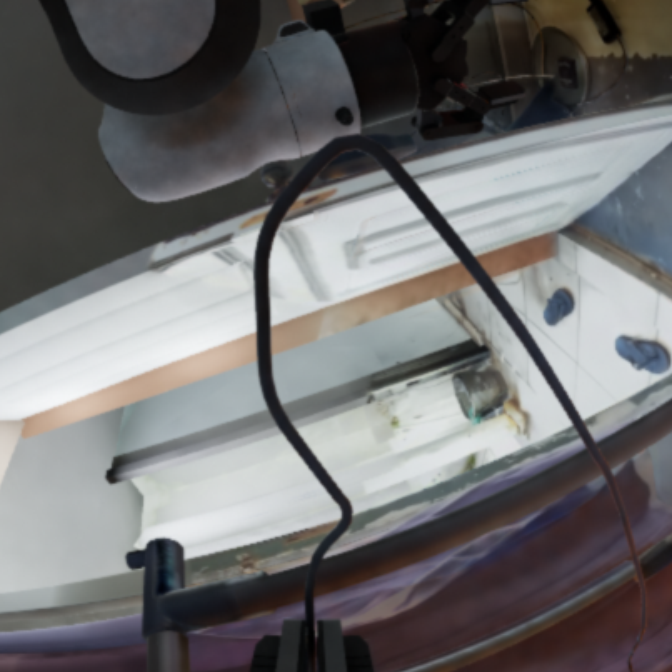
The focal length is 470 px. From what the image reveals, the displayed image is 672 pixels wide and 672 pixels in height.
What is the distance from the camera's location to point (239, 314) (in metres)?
1.124

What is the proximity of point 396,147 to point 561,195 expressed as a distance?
0.546 m

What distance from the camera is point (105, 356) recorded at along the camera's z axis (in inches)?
40.47

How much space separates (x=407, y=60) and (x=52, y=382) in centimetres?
116.7

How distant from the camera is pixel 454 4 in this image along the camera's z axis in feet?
0.947

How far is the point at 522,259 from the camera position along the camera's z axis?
155.2cm

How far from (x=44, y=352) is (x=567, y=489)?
0.919m

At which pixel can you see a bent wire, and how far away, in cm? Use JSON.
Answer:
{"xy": [591, 446], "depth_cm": 9.5}

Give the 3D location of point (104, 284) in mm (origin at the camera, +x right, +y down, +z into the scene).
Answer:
(-343, -76, 641)

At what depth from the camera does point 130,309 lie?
0.783 meters

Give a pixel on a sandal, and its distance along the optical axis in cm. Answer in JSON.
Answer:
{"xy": [636, 352], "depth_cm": 126.7}

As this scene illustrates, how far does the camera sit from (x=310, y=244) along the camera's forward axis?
2.637 feet

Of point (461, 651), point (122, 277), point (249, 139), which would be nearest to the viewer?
point (249, 139)

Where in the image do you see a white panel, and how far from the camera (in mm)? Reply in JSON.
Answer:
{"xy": [4, 371], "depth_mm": 811}

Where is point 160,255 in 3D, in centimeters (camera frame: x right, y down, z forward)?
(-25.3, -11.6, 64.7)

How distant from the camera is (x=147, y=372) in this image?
143.2 cm

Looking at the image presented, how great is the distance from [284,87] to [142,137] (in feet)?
0.325

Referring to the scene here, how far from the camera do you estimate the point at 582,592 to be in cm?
37.8

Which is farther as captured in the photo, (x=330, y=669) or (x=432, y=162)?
(x=432, y=162)

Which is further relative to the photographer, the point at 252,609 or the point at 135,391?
the point at 135,391
